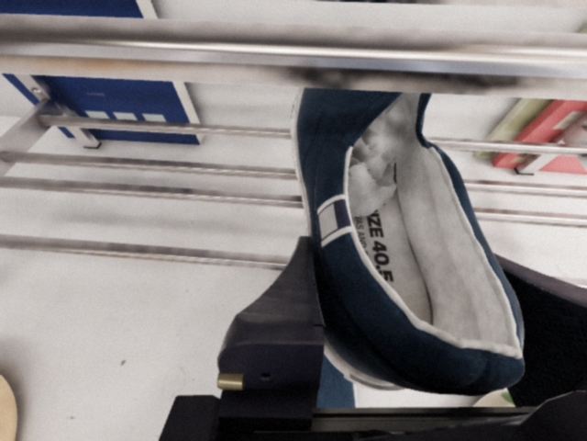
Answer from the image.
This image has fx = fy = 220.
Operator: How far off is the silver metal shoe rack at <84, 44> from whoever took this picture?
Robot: Roughly 1.9 in
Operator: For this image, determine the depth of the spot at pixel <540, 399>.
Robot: Roughly 2.8 in
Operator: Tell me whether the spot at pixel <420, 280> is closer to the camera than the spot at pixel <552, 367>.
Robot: No
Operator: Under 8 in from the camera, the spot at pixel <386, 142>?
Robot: Yes
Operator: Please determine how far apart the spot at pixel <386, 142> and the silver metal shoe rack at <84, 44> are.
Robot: Roughly 5.3 in
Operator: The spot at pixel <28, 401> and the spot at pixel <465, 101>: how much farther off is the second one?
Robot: Roughly 3.7 in
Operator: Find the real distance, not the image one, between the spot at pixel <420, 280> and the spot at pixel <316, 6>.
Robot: Roughly 10.6 in
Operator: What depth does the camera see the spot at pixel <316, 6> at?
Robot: Roughly 8.5 in
